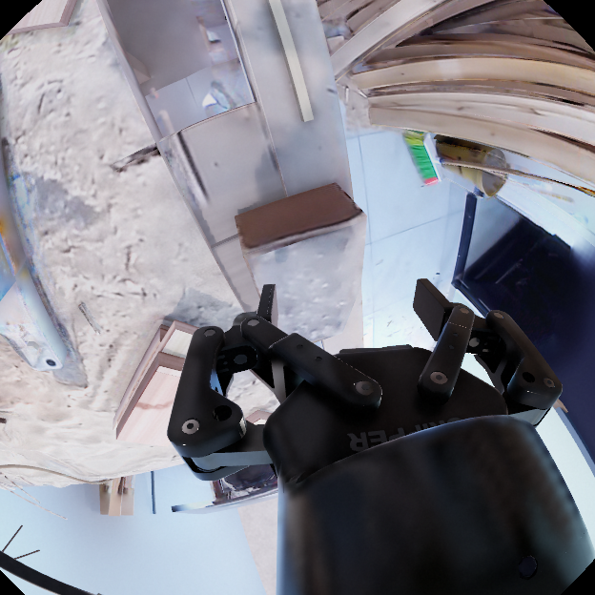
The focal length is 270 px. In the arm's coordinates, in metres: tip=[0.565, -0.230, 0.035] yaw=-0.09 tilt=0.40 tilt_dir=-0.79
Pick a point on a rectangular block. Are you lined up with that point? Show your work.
Rectangular block: pixel (315, 281)
Spot straight below the gripper: (319, 251)
Offset right in the image ~ -0.003 m
Offset up in the image ~ -0.030 m
Image right, in the arm's axes = (cos(yaw), sin(yaw)) = (cos(-0.09), sin(-0.09)) = (0.996, -0.090)
Image up, in the arm's axes = (-sin(yaw), cos(yaw)) = (0.090, 0.996)
Move = offset right * image right + offset up * image up = -0.003 * (0.996, -0.090) + (-0.030) * (0.090, 0.996) = (-0.006, -0.030) m
Target = tip + move = (0.565, -0.230) + (-0.006, -0.030) = (0.559, -0.260) m
Length of the move = sqrt((-0.006)**2 + (-0.030)**2) = 0.031 m
Lined up (within 0.02 m)? 0.031 >= 0.02, so no
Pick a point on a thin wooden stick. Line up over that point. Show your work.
Thin wooden stick: pixel (290, 51)
Spot straight below the gripper: (319, 251)
Offset right in the image ~ 0.002 m
Offset up in the image ~ 0.146 m
Image right, in the arm's axes = (cos(yaw), sin(yaw)) = (cos(-0.09), sin(-0.09)) = (0.996, -0.090)
Image up, in the arm's axes = (-sin(yaw), cos(yaw)) = (0.090, 0.996)
Move = offset right * image right + offset up * image up = 0.002 * (0.996, -0.090) + 0.146 * (0.090, 0.996) = (0.015, 0.145) m
Target = tip + move = (0.565, -0.230) + (0.015, 0.145) = (0.580, -0.085) m
Length of the move = sqrt(0.015**2 + 0.145**2) = 0.146 m
Lined up to begin with (within 0.02 m)? 0.146 >= 0.02, so no
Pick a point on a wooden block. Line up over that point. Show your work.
Wooden block: pixel (140, 370)
Spot straight below the gripper: (319, 251)
Offset right in the image ~ -0.195 m
Offset up in the image ~ -0.113 m
Image right, in the arm's axes = (cos(yaw), sin(yaw)) = (cos(-0.09), sin(-0.09)) = (0.996, -0.090)
Image up, in the arm's axes = (-sin(yaw), cos(yaw)) = (0.090, 0.996)
Move = offset right * image right + offset up * image up = -0.195 * (0.996, -0.090) + (-0.113) * (0.090, 0.996) = (-0.204, -0.095) m
Target = tip + move = (0.565, -0.230) + (-0.204, -0.095) = (0.361, -0.325) m
Length of the move = sqrt((-0.204)**2 + (-0.095)**2) = 0.225 m
Lined up to begin with (within 0.02 m)? 0.225 >= 0.02, so no
